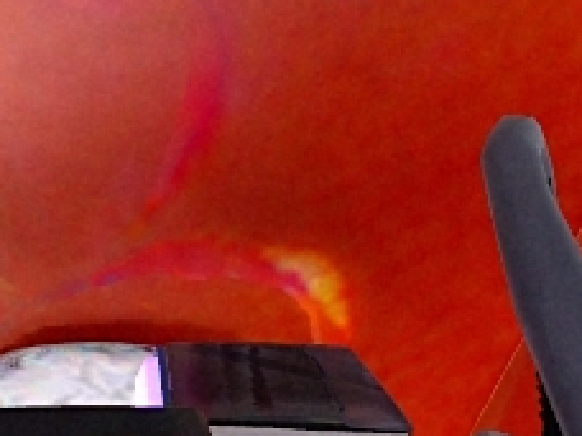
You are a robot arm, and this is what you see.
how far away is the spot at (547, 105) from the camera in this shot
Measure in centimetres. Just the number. 19.8
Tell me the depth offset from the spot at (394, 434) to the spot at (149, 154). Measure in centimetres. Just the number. 7.5
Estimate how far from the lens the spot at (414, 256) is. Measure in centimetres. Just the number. 20.3
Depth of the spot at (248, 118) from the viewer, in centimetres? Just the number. 18.2
